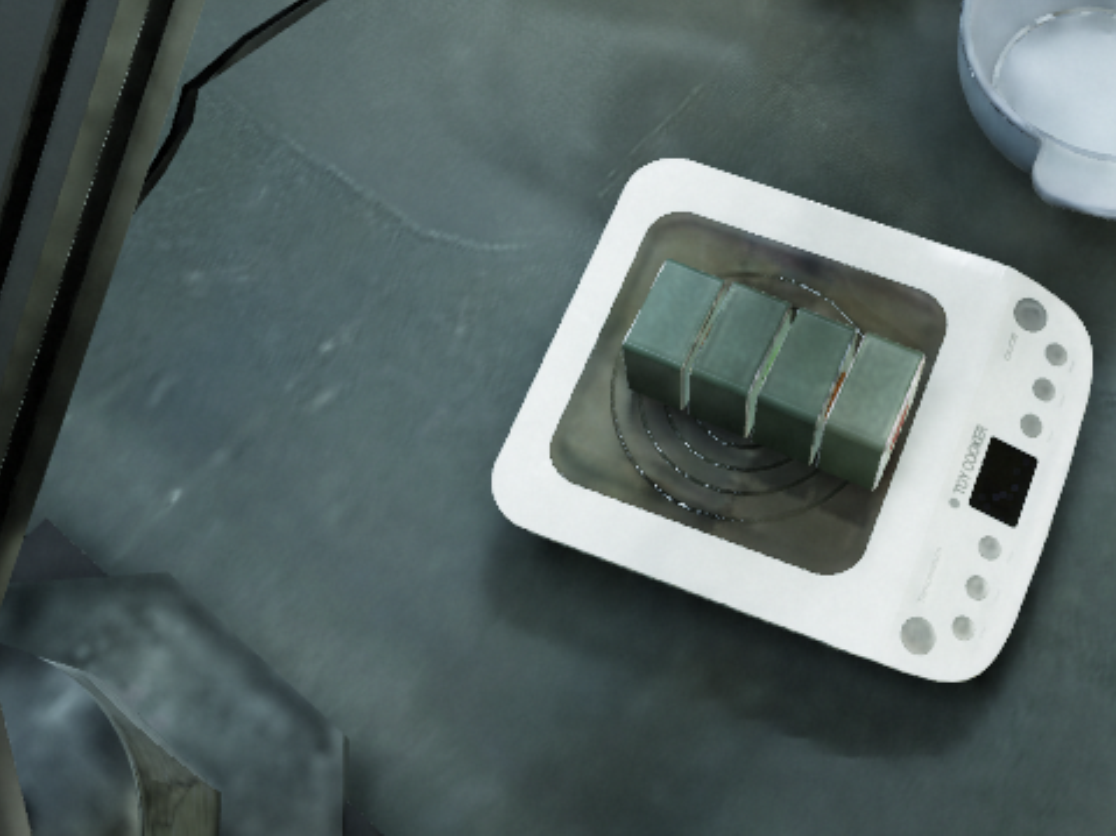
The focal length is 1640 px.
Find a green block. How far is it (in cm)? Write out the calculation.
Position in the image: (867, 441)
Opposite edges: (841, 477), (897, 342)
Size in pixels = √((897 - 841)² + (477 - 342)²) = 146 px
Actual size ≈ 5.0 cm
Distance = focal length × actual size / size in pixels = 1640 × 5.0 / 146 = 56.2 cm
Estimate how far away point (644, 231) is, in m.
0.59
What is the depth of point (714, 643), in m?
0.57
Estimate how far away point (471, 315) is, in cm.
61.9
